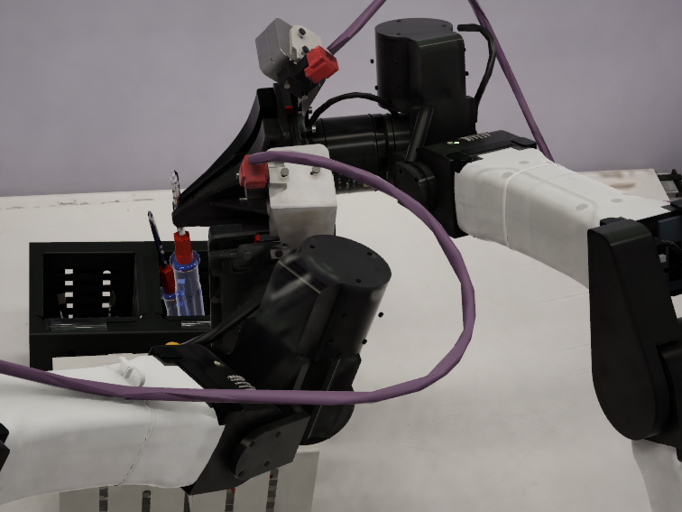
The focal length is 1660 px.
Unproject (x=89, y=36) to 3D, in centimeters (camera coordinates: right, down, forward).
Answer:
(-22.6, -19.8, 149.8)

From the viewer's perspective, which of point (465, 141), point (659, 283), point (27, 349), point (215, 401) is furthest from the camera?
point (27, 349)

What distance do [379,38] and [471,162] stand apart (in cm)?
13.5

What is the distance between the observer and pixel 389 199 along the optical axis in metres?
1.655

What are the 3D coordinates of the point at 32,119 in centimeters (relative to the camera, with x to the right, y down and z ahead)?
(-28.8, -12.7, 154.7)

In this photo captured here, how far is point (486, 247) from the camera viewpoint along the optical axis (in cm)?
161.6

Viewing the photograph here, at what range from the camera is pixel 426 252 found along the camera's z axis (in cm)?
160.1

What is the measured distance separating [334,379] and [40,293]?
0.397 m

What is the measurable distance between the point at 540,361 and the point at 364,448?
0.201 meters

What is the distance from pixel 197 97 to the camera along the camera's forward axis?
1.567 metres

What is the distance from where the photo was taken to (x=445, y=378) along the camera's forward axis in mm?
1477

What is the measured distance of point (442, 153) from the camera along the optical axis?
1.147 m

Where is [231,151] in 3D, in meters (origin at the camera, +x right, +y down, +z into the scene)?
(-0.081, -0.078, 1.236)

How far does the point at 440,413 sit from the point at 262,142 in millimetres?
365

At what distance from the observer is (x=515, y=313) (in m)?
1.551

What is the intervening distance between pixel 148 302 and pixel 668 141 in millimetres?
663

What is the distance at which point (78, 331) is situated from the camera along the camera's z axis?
50.70 inches

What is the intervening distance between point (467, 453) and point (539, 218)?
404 mm

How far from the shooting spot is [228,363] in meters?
1.000

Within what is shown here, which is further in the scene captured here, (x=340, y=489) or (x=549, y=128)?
(x=549, y=128)

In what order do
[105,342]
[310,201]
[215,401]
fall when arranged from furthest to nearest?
1. [105,342]
2. [310,201]
3. [215,401]

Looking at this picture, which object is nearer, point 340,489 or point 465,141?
point 465,141

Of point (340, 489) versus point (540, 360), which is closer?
point (340, 489)
